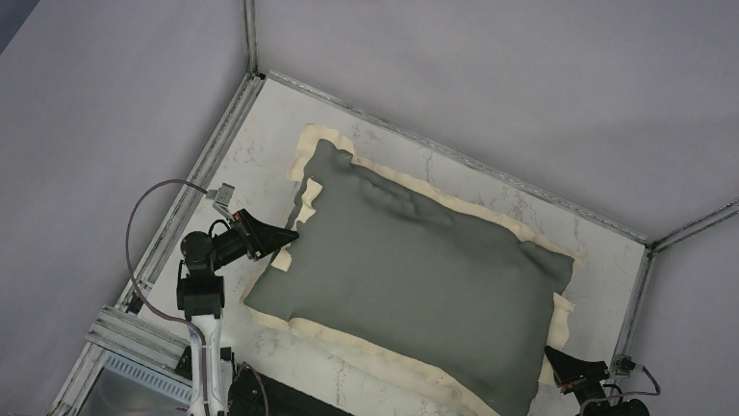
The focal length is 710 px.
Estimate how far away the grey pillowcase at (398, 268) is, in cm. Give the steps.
Actual size: about 63.6 cm
Edges: (287, 222), (567, 339)
Size in pixels = sqrt((567 - 287)^2 + (339 - 222)^2) = 303 px
Depth = focal length * actual size / size in pixels = 710 * 63.6 / 303 = 149.0 cm
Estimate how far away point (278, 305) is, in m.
1.396
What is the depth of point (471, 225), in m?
1.528
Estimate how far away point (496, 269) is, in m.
1.454
